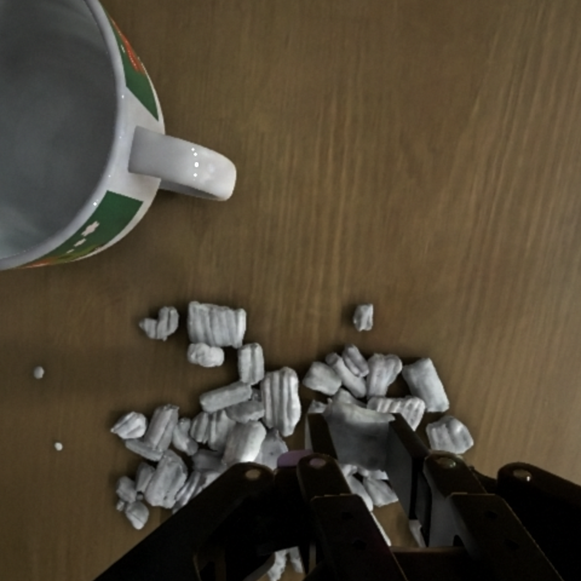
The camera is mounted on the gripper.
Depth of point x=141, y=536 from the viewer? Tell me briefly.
253 millimetres or so.

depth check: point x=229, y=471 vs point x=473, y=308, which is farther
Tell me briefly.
Point x=473, y=308, it's more distant.

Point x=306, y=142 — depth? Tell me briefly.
Its depth is about 232 millimetres.

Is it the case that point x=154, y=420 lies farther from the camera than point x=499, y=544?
Yes.

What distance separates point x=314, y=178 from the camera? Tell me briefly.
Approximately 234 millimetres.

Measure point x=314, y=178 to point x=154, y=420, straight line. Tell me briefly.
It comes to 165 millimetres.

